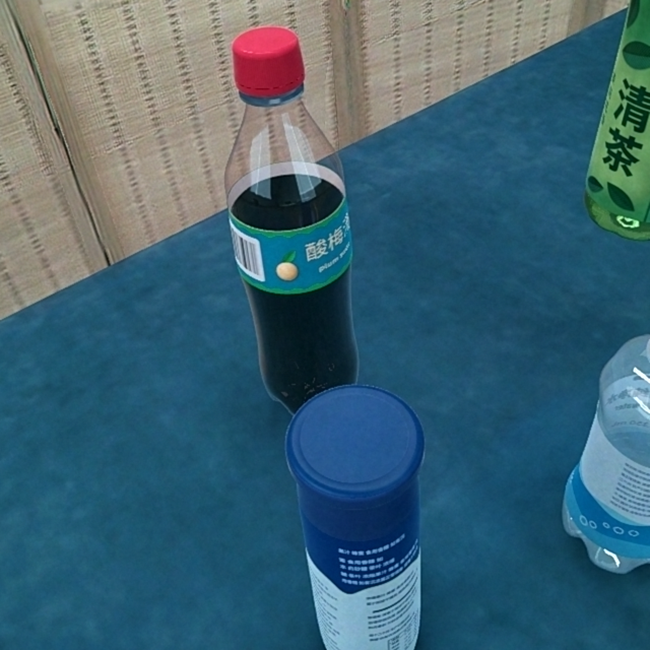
<question>Which is closer to where the photo was taken from, the spot at (38, 193) or the dark drink bottle seen at (285, 270)?</question>
<answer>the dark drink bottle seen at (285, 270)</answer>
<question>Determine whether the spot at (372, 384) is positioned at a distance of less than 0.32 meters from the camera. True or false?</question>
<answer>false</answer>
<question>How far is the spot at (152, 131) from me, looking through this camera?</question>
<answer>about 1.188 meters</answer>
<question>What's the z-distance of the spot at (299, 68) from the camera?</question>
<answer>about 0.321 meters</answer>
